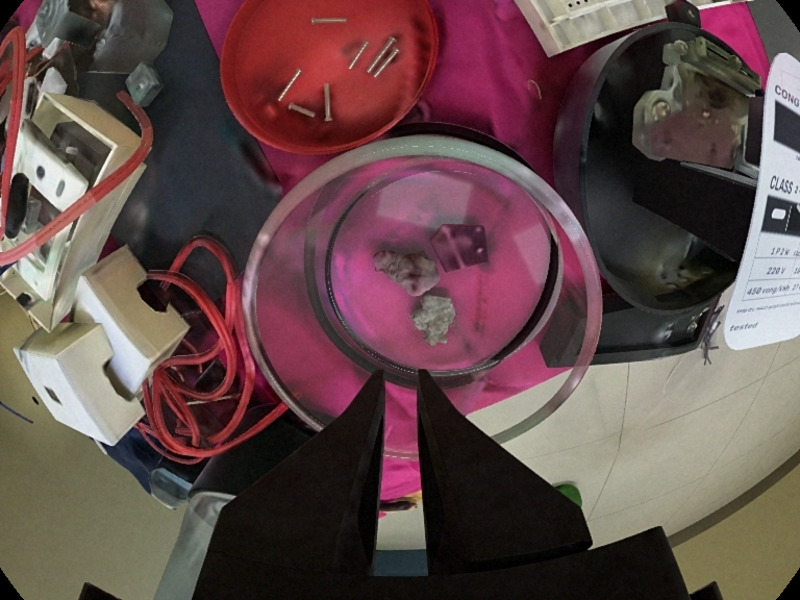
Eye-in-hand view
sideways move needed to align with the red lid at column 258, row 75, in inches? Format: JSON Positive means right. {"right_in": -2.9}
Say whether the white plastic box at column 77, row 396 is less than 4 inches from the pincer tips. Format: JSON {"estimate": false}
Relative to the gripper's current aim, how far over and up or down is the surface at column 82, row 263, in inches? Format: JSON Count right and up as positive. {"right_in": -8.6, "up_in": 1.1}
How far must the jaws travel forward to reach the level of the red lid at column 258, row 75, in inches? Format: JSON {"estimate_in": 3.4}
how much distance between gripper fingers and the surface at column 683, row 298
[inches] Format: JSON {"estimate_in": 6.9}
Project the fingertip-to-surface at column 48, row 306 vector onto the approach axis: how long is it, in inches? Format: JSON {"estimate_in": 2.2}
